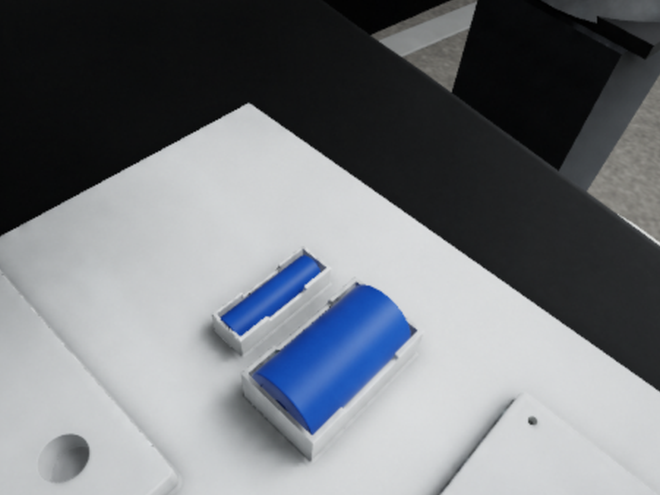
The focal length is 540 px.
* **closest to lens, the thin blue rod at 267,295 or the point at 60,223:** The thin blue rod at 267,295
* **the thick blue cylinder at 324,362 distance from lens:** 193 millimeters
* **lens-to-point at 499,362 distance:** 233 millimeters
